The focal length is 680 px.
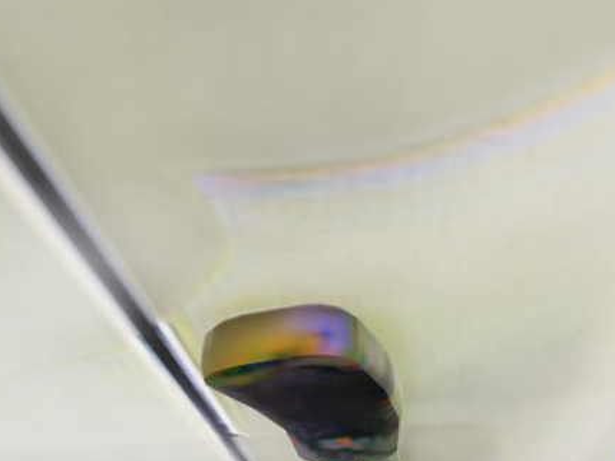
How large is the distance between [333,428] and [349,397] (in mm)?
18

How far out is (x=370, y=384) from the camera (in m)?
0.117

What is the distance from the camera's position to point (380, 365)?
4.66 inches

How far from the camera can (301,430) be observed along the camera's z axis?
0.137m

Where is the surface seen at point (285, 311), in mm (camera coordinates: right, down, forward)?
(-3, 13, 109)

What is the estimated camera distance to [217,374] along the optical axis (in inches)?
4.26

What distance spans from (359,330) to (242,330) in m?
0.019

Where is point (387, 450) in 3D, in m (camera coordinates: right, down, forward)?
(0.018, 0.048, 0.143)

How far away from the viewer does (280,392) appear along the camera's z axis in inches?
4.58

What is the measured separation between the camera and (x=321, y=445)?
0.471 feet

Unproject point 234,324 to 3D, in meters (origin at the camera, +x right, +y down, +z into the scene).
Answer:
(-0.011, 0.015, 0.110)

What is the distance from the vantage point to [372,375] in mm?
115

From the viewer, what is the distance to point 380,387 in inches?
4.70

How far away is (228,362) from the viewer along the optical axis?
10.7cm
